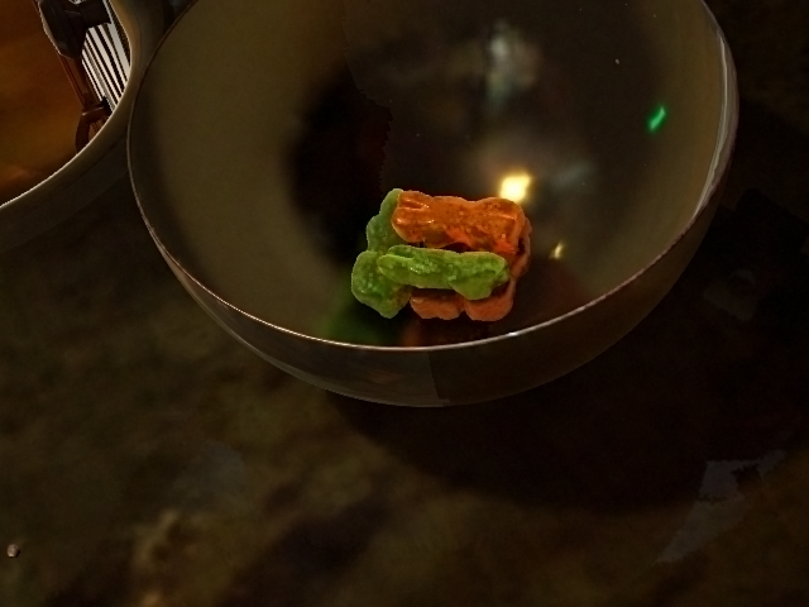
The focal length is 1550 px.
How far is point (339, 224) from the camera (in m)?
0.359
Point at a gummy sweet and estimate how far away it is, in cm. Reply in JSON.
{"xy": [503, 292], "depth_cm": 33.6}
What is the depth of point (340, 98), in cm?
36.2
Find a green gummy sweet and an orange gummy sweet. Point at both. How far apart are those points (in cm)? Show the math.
Green gummy sweet: at (439, 263), depth ≈ 33.3 cm
Orange gummy sweet: at (419, 211), depth ≈ 34.1 cm
Offset in the image plane ≈ 1.2 cm
Depth offset = 34.1 - 33.3 = 0.8 cm
Total distance = sqrt(offset in the image plane^2 + depth offset^2) = sqrt(1.2^2 + 0.8^2) = 1.4 cm
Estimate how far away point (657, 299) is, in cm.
29.1
